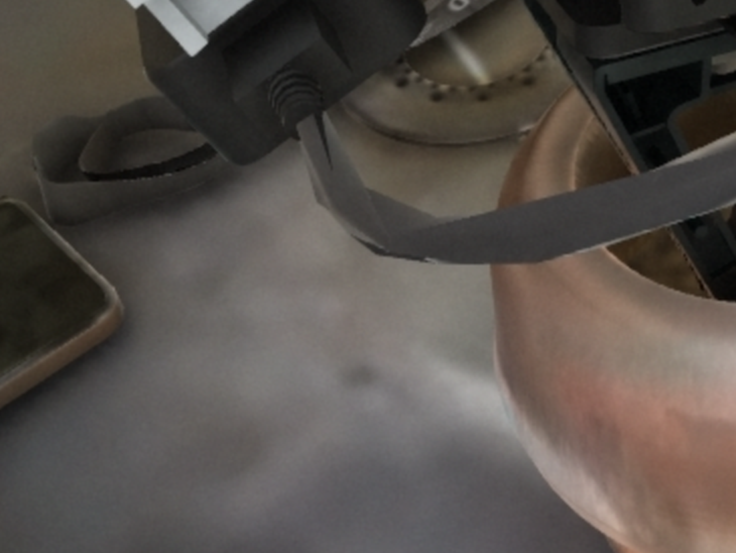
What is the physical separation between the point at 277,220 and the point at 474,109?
0.071m

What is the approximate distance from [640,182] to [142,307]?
0.319 m

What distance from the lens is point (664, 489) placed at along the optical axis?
0.280 m

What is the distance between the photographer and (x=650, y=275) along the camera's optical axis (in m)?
0.334

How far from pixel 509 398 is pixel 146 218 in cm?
19.5

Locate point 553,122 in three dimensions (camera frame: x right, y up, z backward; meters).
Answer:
(0.037, 0.031, -0.304)

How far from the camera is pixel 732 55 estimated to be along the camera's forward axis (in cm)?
23.6

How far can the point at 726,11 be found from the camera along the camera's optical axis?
206 millimetres

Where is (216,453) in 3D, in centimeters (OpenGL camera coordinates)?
(-4.0, -4.7, -41.0)

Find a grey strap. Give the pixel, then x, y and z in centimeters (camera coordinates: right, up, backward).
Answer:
[65, 198], at (-9.3, 2.4, -47.7)

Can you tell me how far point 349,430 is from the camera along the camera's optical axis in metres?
0.405

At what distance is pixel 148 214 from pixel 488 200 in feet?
0.355

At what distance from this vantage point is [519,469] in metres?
0.384

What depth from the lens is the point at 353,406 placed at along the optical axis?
410 millimetres

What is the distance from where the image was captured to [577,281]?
0.276m
